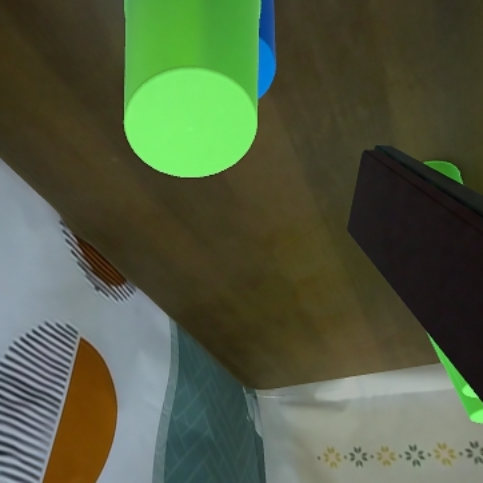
The forward offset of the green cup seen at (x=203, y=134) from the gripper's fingertips along the gripper's pointing direction is 5cm.
The forward offset of the surface at (x=186, y=52) from the gripper's fingertips along the gripper's pointing direction is 5cm.
The forward offset of the surface at (x=267, y=56) from the gripper's fingertips along the gripper's pointing direction is 13cm.
In the tool frame, the up-or-down offset from the tool line to the surface at (x=267, y=56) is 2cm up.
With respect to the gripper tips, the lateral displacement of the surface at (x=267, y=56) is 4cm right.
